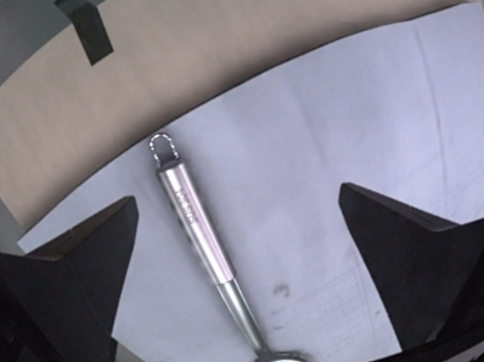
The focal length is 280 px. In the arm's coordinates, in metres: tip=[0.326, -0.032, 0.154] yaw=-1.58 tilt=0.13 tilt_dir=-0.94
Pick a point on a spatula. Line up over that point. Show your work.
Spatula: at (208, 238)
Where the gripper would land: (218, 154)
Error right in the picture: about -0.013 m
Error up in the picture: about -0.053 m
Picture right, in the arm's axes = (cos(yaw), sin(yaw)) = (cos(-1.58), sin(-1.58)) = (-0.009, -1.000)
Picture up, in the arm's axes = (-sin(yaw), cos(yaw)) = (1.000, -0.009)
Move = error right * picture right + error up * picture up = -0.013 * (-0.009, -1.000) + (-0.053) * (1.000, -0.009) = (-0.053, 0.013) m
New position = tip + move = (0.326, -0.032) + (-0.053, 0.013) = (0.273, -0.019) m
Distance to move = sqrt((-0.053)^2 + 0.013^2) = 0.055 m
Lined up before the move (within 0.02 m)? 0.055 >= 0.02, so no
